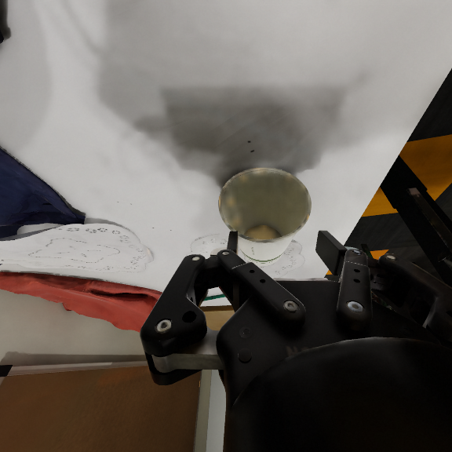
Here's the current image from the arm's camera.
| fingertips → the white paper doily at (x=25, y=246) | 37 centimeters |
